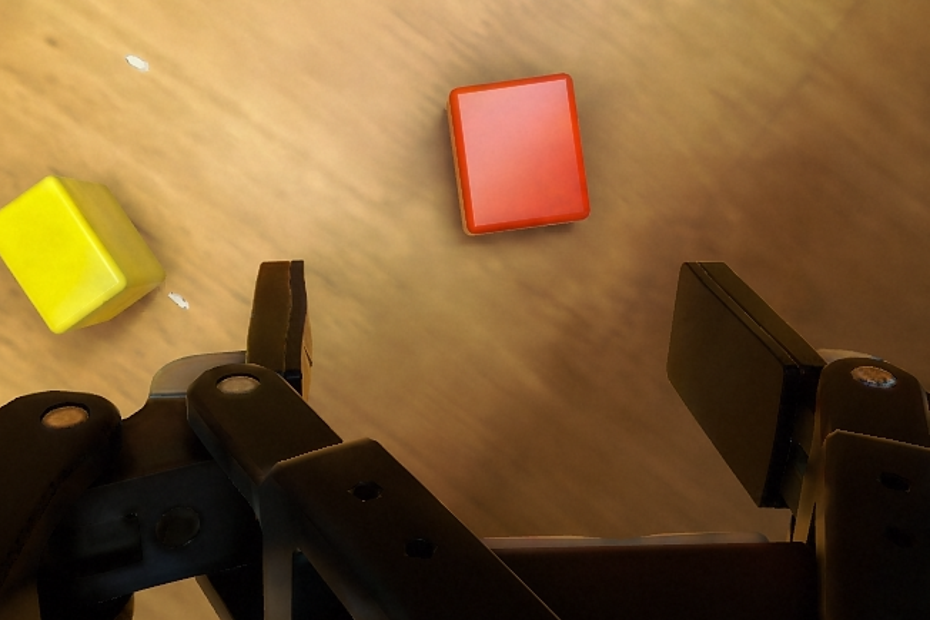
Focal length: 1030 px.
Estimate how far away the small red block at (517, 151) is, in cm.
22.8
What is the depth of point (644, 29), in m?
0.246
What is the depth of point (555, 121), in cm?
22.9
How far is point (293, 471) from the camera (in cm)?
9.5
